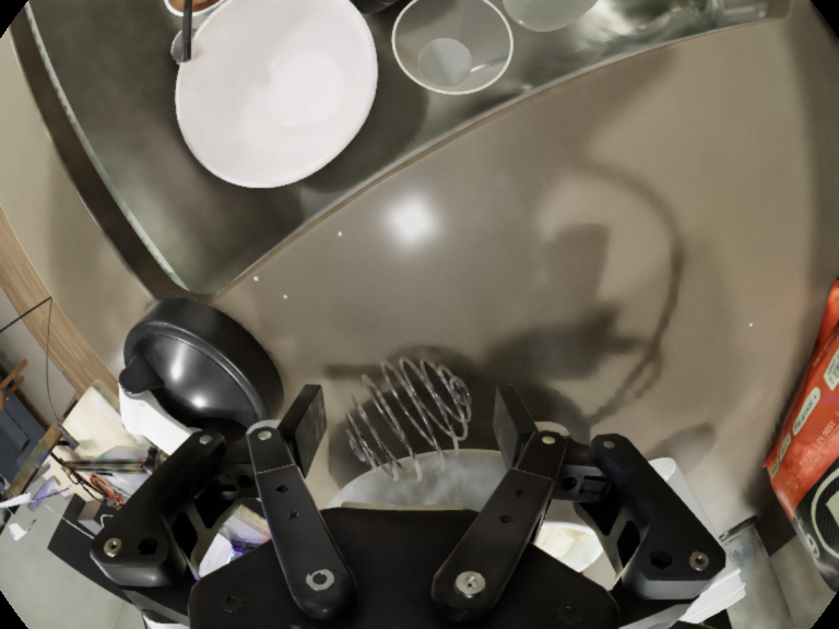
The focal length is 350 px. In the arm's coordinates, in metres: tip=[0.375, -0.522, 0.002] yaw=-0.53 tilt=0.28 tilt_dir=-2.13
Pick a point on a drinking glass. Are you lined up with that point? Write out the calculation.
Drinking glass: pixel (483, 39)
Going straight down, the gripper lands at: (411, 374)
Offset right in the picture ~ 0.049 m
Offset up in the picture ~ 0.182 m
Picture right, in the arm's axes = (cos(yaw), sin(yaw)) = (cos(-0.53), sin(-0.53)) = (0.863, -0.506)
Picture up, in the arm's axes = (-sin(yaw), cos(yaw)) = (0.506, 0.863)
Move = offset right * picture right + offset up * picture up = 0.049 * (0.863, -0.506) + 0.182 * (0.506, 0.863) = (0.134, 0.132) m
Goal = tip + move = (0.375, -0.522) + (0.134, 0.132) = (0.509, -0.390) m
Distance to move = sqrt(0.134**2 + 0.132**2) = 0.188 m
Lined up (within 0.02 m)? 0.188 >= 0.02, so no
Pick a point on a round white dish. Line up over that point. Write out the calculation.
Round white dish: pixel (272, 68)
Going straight down, the gripper lands at: (411, 374)
Offset right in the picture ~ -0.129 m
Offset up in the picture ~ 0.174 m
Picture right, in the arm's axes = (cos(yaw), sin(yaw)) = (cos(-0.53), sin(-0.53)) = (0.863, -0.506)
Picture up, in the arm's axes = (-sin(yaw), cos(yaw)) = (0.506, 0.863)
Move = offset right * picture right + offset up * picture up = -0.129 * (0.863, -0.506) + 0.174 * (0.506, 0.863) = (-0.023, 0.215) m
Goal = tip + move = (0.375, -0.522) + (-0.023, 0.215) = (0.352, -0.307) m
Distance to move = sqrt((-0.023)**2 + 0.215**2) = 0.216 m
Already lined up (within 0.02 m)? 0.216 >= 0.02, so no
